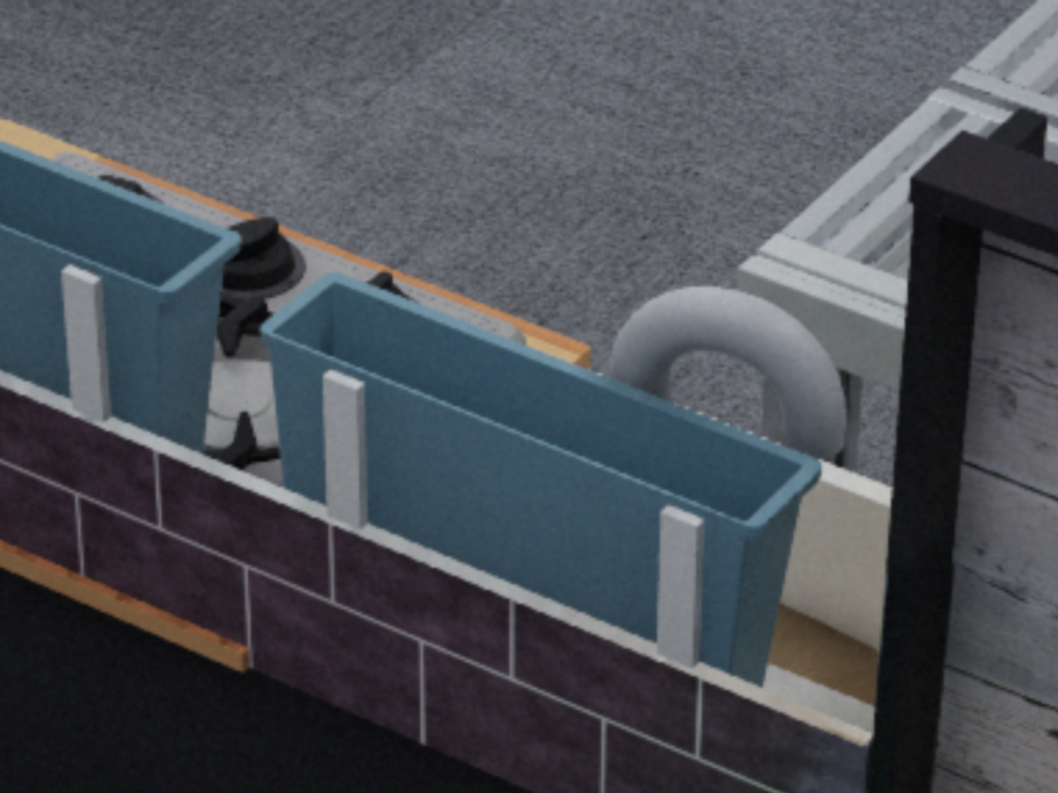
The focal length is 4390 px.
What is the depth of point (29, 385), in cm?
198.2
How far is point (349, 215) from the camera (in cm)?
322.1
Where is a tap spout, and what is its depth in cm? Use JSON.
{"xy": [636, 351], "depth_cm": 185.2}
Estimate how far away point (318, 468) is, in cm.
191.2
